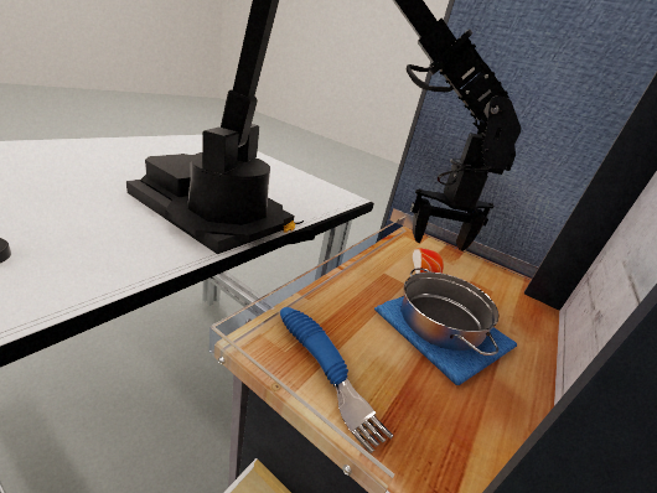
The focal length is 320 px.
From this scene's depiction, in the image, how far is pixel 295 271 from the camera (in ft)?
4.445

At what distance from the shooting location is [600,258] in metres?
0.369

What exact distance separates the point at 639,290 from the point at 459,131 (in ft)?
1.058

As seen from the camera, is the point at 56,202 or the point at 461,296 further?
the point at 56,202

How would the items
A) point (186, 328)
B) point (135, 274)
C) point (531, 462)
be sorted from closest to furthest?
point (531, 462) → point (135, 274) → point (186, 328)

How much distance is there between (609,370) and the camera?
113 mm

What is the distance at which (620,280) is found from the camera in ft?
0.921

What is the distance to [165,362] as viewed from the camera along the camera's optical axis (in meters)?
0.888

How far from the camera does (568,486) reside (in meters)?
0.135

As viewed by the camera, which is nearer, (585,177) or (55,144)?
(585,177)

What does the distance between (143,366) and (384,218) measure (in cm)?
73.6

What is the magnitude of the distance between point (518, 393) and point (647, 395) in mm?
213

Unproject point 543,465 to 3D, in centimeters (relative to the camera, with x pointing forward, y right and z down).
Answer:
(13.9, 9.5, 9.6)

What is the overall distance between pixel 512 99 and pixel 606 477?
0.449 m

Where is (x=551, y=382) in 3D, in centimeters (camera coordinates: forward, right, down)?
(31.2, 22.3, 13.4)

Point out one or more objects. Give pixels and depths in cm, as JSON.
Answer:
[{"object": "silver metal pot", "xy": [438, 316], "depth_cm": 35.9}, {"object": "fork", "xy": [317, 340], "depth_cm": 28.5}, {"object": "blue cloth", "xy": [467, 361], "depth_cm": 30.6}]

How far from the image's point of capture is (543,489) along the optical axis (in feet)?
0.467

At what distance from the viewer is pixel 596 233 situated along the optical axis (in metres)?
0.378
